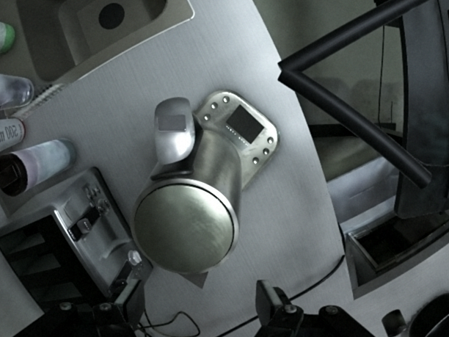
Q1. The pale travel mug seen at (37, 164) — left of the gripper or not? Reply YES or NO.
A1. YES

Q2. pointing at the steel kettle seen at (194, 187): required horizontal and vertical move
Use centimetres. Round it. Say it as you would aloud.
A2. left one centimetre and up six centimetres

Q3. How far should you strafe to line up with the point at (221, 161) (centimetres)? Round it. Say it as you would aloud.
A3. right two centimetres

